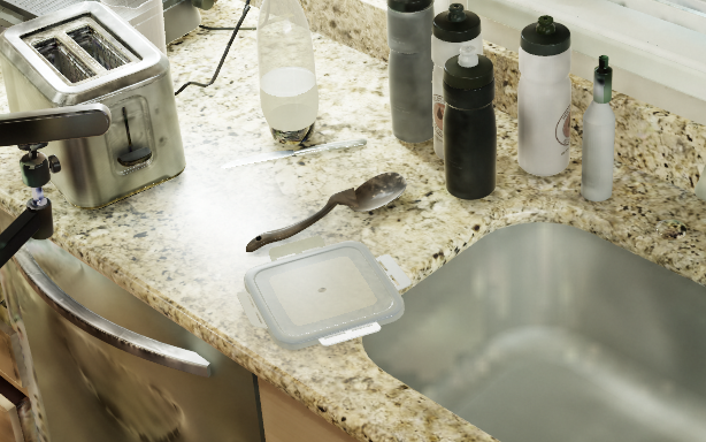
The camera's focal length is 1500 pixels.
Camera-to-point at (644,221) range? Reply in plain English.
It's about 2.04 meters away.
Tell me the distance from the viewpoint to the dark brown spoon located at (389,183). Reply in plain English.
Maybe 2.13 meters.
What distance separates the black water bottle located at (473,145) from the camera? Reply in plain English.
Estimated at 2.04 meters.
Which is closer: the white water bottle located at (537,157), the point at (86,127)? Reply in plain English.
The point at (86,127), it seems.
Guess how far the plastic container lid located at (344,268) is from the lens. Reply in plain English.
Estimated at 1.98 meters.
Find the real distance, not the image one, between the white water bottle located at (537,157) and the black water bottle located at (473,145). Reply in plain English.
My estimate is 0.12 meters.
